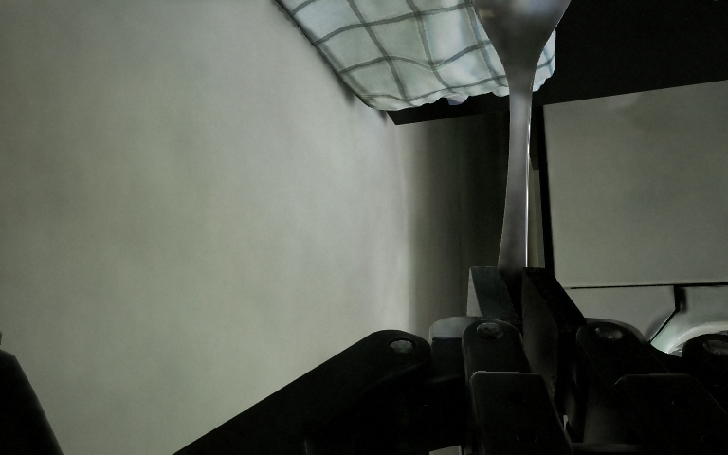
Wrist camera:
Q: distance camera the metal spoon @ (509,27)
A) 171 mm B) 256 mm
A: A)
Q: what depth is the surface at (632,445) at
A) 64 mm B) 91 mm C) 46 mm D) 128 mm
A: B)
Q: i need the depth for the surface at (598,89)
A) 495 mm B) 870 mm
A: A)
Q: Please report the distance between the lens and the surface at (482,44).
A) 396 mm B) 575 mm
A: A)
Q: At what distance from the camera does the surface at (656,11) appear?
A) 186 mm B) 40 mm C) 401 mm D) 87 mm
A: C)
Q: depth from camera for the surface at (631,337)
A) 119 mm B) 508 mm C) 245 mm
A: A)
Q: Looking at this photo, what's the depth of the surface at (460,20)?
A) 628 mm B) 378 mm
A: B)
